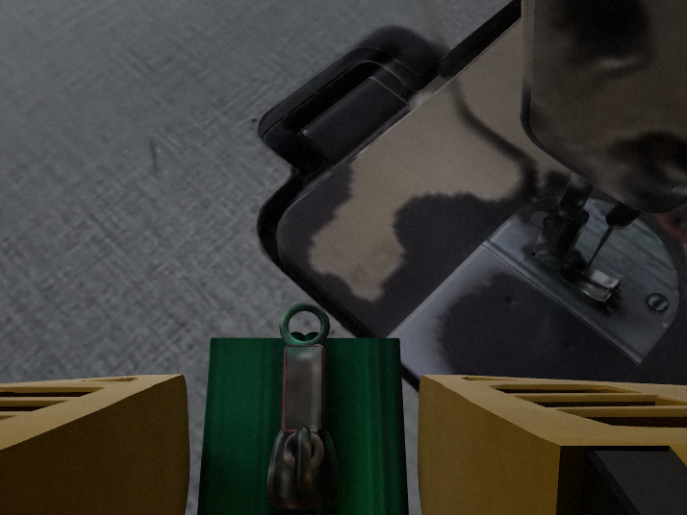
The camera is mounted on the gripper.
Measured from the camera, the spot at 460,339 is 25.8 cm away.
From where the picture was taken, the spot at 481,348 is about 25.6 cm away.
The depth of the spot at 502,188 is 28.7 cm.
